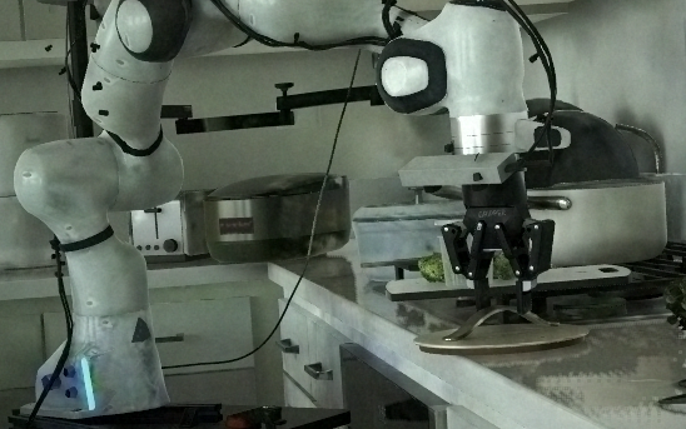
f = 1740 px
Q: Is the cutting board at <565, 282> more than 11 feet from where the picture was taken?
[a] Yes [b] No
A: b
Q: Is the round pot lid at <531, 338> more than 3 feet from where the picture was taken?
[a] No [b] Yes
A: b
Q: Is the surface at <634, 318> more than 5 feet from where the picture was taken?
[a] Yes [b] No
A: a
